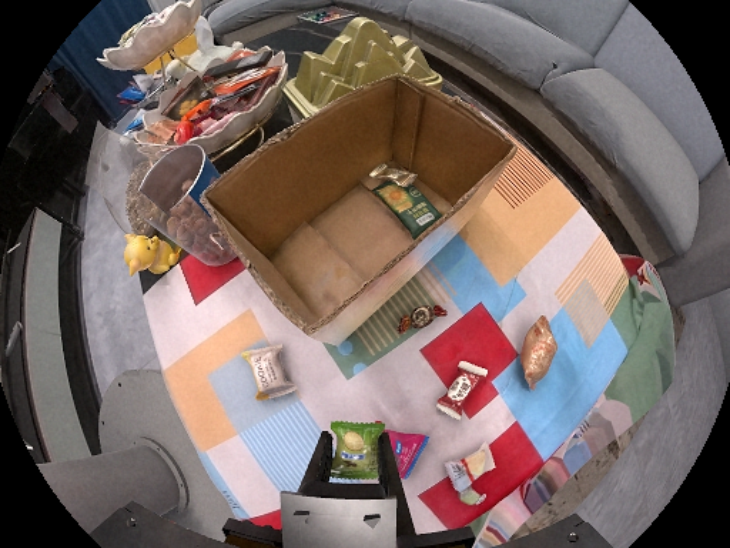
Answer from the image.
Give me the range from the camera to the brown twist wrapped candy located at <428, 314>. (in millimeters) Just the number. 285
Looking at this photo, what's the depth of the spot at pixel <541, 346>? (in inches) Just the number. 9.4
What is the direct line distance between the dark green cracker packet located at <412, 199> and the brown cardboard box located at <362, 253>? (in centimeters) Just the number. 9.3
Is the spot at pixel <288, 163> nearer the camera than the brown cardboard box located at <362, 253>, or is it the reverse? spot at pixel <288, 163>
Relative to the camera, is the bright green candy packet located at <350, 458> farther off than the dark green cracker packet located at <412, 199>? No
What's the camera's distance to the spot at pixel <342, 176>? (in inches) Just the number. 12.1
